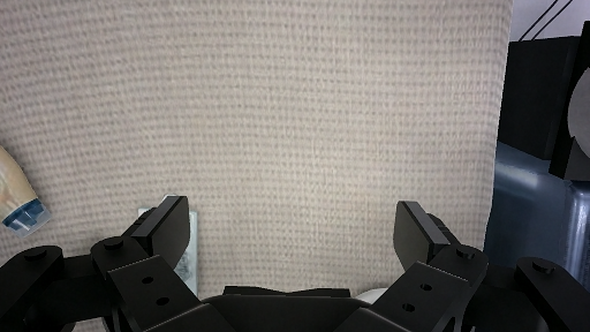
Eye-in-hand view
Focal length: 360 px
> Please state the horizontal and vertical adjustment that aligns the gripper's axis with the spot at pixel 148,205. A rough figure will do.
left: 8 in, then down: 5 in
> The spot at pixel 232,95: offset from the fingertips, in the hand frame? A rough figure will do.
left: 3 in, then up: 1 in, then forward: 11 in
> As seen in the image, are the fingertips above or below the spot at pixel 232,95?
below
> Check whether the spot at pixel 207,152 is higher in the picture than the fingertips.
yes
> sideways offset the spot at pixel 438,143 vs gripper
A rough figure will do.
right: 7 in
